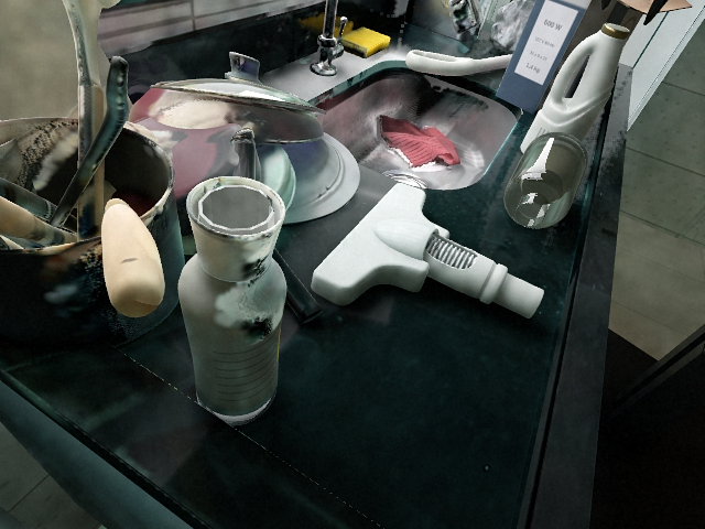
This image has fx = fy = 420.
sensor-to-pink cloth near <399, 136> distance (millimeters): 924
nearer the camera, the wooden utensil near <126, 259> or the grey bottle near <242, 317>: wooden utensil
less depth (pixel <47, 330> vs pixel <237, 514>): pixel <237, 514>
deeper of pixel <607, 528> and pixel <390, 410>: pixel <607, 528>
